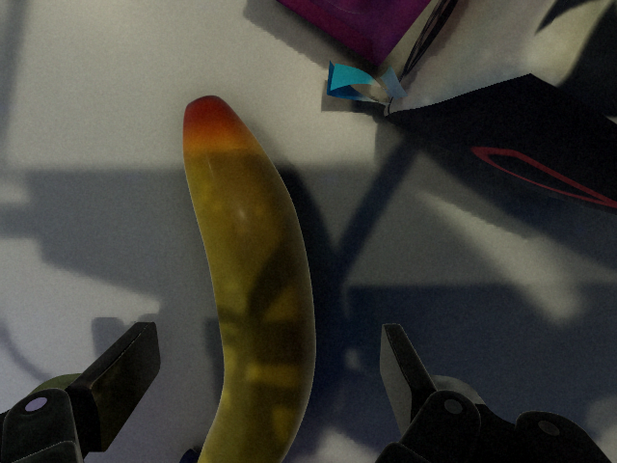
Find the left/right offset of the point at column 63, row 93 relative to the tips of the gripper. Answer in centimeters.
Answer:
Should be 8.1 cm to the left.
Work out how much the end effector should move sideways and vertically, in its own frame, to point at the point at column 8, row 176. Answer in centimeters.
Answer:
Move the gripper 11.0 cm to the left and 6.2 cm up.
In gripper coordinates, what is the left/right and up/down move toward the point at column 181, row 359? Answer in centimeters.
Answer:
The sideways and vertical offset from the gripper's axis to the point at column 181, row 359 is 4.6 cm to the left and 2.6 cm down.
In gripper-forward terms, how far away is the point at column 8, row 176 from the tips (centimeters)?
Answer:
1.1 cm more.
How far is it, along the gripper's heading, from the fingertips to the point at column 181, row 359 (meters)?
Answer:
Still 0.012 m.
